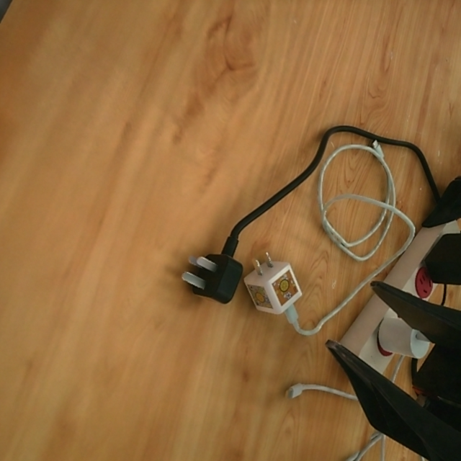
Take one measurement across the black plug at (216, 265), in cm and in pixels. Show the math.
True size ≈ 4.2 cm
Opposite edges: (190, 255), (241, 275)
Apparent size = sqrt((241 - 190)^2 + (275 - 255)^2) = 55 px
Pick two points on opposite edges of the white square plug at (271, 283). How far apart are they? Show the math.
True size ≈ 4.8 cm
Opposite edges: (262, 263), (284, 311)
Apparent size = sqrt((284 - 262)^2 + (311 - 263)^2) = 53 px
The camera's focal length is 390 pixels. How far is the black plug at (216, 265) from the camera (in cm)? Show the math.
Distance = focal length * true size / apparent size = 390 * 4.2 / 55 = 29.8 cm
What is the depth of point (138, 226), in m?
0.288
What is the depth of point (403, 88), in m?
0.494
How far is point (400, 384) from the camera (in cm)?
47.6
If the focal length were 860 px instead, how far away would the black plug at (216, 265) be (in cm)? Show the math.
Distance = focal length * true size / apparent size = 860 * 4.2 / 55 = 65.7 cm
